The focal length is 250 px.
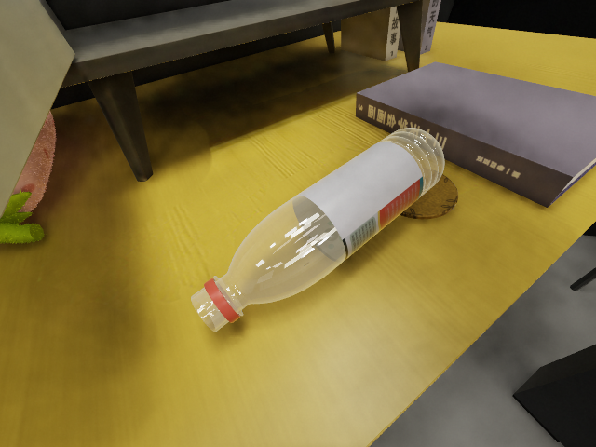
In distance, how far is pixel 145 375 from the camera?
0.169 metres

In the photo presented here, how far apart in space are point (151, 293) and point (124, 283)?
0.031 meters

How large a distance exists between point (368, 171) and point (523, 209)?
0.161m

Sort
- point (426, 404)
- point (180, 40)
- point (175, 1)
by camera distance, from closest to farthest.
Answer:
1. point (180, 40)
2. point (175, 1)
3. point (426, 404)

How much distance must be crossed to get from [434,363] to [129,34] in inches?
17.62

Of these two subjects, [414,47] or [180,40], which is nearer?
[180,40]

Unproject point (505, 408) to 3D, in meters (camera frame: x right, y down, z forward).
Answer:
(0.592, 0.524, 0.658)

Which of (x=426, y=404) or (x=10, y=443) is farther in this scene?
(x=426, y=404)

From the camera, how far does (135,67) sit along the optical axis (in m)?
0.246

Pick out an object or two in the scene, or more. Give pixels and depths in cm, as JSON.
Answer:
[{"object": "clear plastic bottle", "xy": [366, 198], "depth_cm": 16.9}, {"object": "purple book", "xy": [521, 157], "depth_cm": 20.8}]

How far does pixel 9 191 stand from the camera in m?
0.081

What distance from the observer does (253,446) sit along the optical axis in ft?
0.443

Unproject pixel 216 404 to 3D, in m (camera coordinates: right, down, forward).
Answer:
(-0.047, 0.108, 0.151)

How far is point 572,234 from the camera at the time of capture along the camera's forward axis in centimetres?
18.8

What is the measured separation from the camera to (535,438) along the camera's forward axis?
61.0 centimetres

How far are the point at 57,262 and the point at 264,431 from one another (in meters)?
0.252

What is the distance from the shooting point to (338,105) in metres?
0.408

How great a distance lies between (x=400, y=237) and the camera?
211 mm
